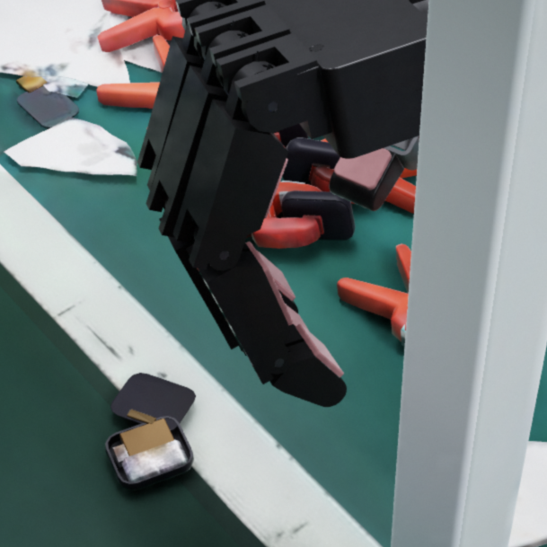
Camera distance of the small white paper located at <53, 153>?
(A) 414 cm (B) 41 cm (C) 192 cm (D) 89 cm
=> (D)
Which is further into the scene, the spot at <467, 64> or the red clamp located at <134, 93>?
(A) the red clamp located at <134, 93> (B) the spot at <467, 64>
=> (A)
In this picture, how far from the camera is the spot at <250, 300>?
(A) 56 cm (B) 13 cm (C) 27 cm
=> (A)
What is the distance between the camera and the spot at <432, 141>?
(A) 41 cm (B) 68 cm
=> (A)
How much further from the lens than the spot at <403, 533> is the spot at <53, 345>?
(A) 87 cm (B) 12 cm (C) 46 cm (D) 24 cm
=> (D)
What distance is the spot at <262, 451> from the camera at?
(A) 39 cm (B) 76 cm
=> (B)
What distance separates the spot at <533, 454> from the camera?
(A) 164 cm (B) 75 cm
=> (B)
